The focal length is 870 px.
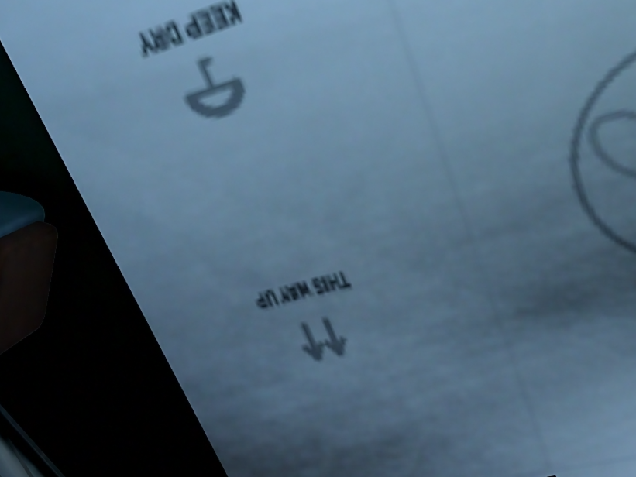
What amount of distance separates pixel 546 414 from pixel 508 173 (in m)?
0.04

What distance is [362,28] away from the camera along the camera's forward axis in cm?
11.1

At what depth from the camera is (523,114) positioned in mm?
114

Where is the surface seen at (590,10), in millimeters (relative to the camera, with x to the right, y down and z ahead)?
(33, -28, 106)

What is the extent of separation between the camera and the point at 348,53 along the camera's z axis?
0.11 meters

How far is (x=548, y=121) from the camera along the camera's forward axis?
0.373 feet

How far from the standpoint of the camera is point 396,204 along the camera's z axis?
12.2 cm

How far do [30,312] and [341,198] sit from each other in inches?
2.12

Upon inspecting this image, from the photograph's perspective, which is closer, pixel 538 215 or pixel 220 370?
pixel 538 215

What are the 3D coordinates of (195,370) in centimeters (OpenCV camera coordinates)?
(-2.0, 2.1, 14.1)

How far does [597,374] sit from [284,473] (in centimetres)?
5.4

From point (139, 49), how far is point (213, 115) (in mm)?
13

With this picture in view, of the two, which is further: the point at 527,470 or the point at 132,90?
the point at 527,470

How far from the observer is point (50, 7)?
116 millimetres

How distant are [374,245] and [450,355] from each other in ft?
0.07

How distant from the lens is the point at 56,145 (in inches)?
4.95

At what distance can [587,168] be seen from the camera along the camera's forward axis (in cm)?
11.6

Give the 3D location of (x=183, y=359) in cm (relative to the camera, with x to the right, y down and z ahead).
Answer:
(-2.2, 2.0, 14.1)

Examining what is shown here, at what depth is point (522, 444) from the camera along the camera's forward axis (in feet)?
0.46
